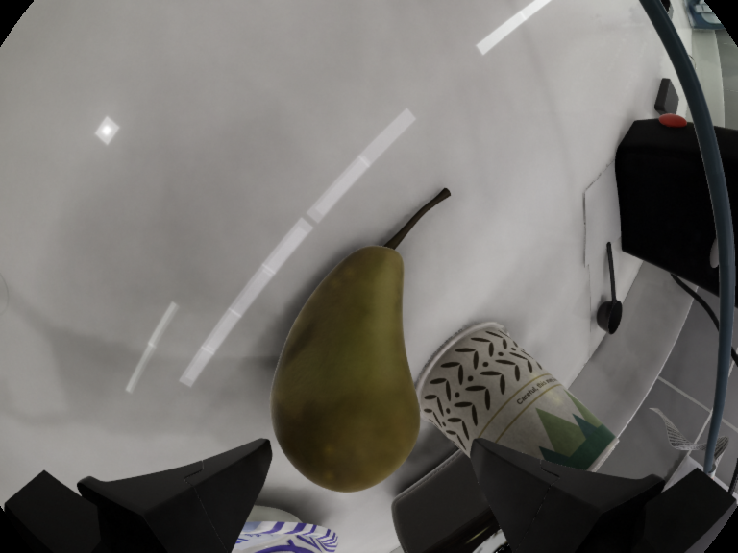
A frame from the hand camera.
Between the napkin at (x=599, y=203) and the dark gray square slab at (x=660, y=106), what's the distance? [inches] Somewhere around 9.9 inches.
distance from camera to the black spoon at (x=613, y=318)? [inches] I'd estimate 10.7 inches.
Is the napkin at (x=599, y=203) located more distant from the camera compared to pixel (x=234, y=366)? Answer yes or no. Yes
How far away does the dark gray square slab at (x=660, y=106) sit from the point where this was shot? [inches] 8.5 inches from the camera.
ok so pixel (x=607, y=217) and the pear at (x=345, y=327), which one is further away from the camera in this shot Pixel (x=607, y=217) sits farther back.
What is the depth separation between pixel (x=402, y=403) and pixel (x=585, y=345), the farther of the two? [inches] Roughly 7.6 inches.
